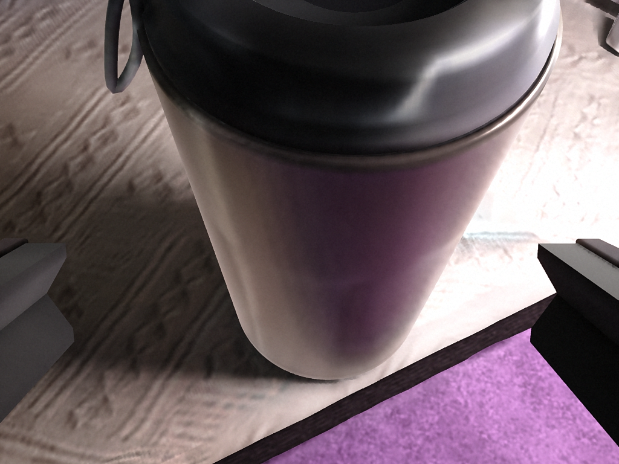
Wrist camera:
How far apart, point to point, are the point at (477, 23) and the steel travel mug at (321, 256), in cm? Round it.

approximately 6 cm

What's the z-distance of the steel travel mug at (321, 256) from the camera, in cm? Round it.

approximately 15 cm

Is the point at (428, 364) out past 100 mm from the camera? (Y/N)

Y

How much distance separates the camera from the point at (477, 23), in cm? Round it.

approximately 11 cm

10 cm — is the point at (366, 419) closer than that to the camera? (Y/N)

N

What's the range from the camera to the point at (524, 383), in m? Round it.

approximately 0.24 m

